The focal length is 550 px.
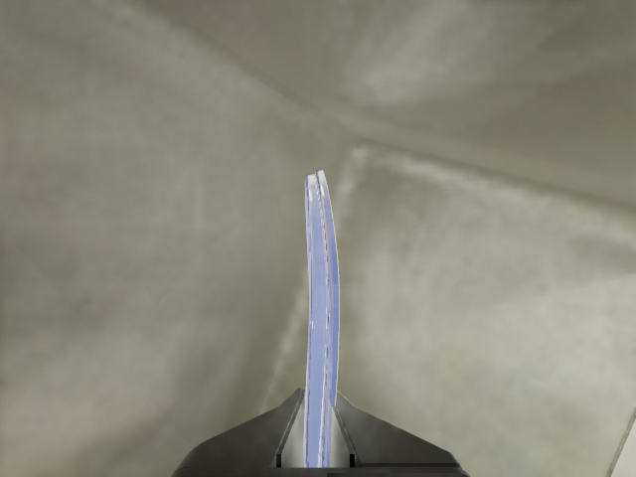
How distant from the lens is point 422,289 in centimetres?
35.0

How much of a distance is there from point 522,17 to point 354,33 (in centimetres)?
5.7

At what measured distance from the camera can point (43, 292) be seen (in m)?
0.22

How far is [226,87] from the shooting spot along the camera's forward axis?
25.5cm

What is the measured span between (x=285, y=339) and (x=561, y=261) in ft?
0.61

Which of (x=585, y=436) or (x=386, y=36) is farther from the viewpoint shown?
(x=585, y=436)

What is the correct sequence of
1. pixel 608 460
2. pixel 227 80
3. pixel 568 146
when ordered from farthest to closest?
pixel 608 460 > pixel 227 80 > pixel 568 146

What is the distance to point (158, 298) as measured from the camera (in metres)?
0.27

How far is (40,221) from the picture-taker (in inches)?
8.01

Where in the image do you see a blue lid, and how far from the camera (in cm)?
(323, 289), 16.6 cm

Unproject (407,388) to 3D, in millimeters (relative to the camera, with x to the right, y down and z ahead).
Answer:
(58, 96, 349)

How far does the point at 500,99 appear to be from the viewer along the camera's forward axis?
0.594 feet

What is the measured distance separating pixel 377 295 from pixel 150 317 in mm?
153

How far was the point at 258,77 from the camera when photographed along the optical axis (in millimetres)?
263

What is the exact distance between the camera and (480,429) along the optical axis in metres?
0.33

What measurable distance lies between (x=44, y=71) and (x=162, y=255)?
0.345ft

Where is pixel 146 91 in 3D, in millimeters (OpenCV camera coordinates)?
(-69, -59, 219)

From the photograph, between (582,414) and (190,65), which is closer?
(190,65)
